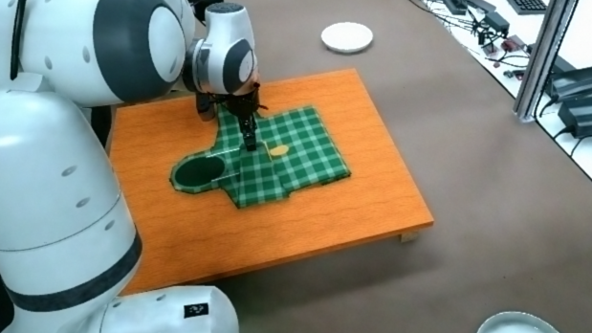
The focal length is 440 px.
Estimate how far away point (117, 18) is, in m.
0.354
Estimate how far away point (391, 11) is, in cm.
177.9
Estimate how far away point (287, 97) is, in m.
1.236
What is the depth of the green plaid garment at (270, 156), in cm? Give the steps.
Physical span ≈ 37.5 cm
Endpoints: (190, 154), (343, 159)
Apparent span = √((343 − 190)² + (159 − 154)²) = 153 px
Distance = focal length × physical span / apparent span = 440 × 37.5 / 153 = 107.8 cm
